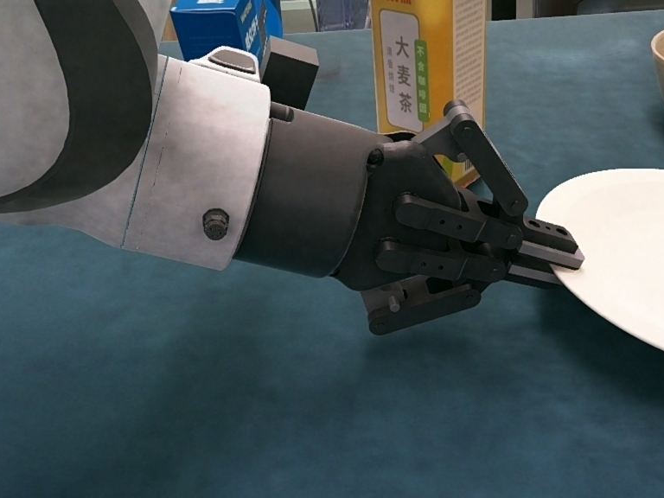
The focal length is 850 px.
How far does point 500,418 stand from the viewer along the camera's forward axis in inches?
15.69

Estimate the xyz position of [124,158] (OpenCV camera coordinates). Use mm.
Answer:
(-62, -27, 259)

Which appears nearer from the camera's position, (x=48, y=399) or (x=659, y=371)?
(x=659, y=371)

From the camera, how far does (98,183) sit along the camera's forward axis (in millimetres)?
264

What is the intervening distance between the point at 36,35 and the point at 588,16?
0.75 metres

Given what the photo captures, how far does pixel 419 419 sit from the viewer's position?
15.89 inches

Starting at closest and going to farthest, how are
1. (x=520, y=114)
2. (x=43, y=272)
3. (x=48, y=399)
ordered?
1. (x=48, y=399)
2. (x=43, y=272)
3. (x=520, y=114)

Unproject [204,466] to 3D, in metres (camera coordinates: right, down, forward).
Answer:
(-0.058, 0.100, 0.393)

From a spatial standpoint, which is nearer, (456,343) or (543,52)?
(456,343)

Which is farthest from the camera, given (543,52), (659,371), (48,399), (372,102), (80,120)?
(543,52)

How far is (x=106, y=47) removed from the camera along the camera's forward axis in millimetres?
227

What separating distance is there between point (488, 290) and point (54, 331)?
0.25 meters

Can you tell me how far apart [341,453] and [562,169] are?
0.30 meters

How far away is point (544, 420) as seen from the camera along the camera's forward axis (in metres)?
0.40

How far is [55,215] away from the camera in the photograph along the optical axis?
0.36m

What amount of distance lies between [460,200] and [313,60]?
104 millimetres

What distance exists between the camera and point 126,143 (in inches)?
9.89

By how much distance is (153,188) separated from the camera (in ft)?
1.14

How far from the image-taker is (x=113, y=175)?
0.871 feet

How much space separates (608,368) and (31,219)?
28.0 cm

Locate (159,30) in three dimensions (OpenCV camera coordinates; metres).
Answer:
(-0.055, -0.070, 0.275)

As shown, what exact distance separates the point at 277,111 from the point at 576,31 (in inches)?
21.30

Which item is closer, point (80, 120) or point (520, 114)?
point (80, 120)
